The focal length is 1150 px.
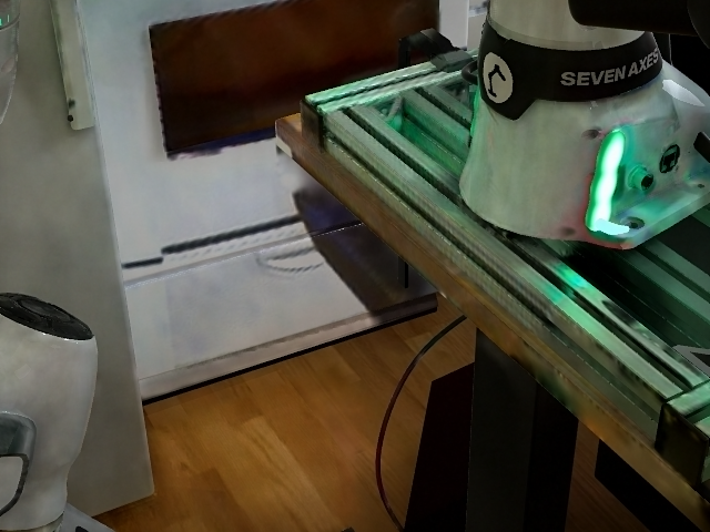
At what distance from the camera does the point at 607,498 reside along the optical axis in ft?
5.557

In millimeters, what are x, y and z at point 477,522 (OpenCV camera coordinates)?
(118, 247, 1107)

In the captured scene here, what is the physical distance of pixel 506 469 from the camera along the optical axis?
102.0cm

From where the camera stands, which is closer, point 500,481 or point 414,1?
point 500,481

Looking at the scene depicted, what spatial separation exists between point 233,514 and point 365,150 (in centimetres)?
86.4

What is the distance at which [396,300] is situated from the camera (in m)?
2.000

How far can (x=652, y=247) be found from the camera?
832mm

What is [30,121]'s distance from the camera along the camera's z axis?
126.8 cm

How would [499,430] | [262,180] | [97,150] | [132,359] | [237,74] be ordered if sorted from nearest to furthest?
1. [499,430]
2. [97,150]
3. [132,359]
4. [237,74]
5. [262,180]

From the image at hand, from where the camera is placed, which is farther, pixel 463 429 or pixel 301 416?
pixel 301 416

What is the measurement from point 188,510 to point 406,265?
60.6 cm

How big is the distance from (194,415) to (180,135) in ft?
1.537

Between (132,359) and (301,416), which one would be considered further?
(301,416)

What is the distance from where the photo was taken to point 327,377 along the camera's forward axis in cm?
192.0

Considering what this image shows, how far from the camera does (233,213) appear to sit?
1762 mm

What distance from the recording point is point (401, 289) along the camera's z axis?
78.42 inches

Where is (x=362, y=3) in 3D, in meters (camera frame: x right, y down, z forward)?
(0.010, -0.382, 1.676)

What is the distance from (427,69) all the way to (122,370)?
0.654m

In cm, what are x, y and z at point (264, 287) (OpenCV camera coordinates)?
(-14.6, 3.5, 186.1)

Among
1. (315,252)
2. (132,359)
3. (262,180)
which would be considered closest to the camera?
(132,359)

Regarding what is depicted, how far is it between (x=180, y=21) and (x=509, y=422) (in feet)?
2.721

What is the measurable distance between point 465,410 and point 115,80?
0.657 meters

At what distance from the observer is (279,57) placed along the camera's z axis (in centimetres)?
165.8
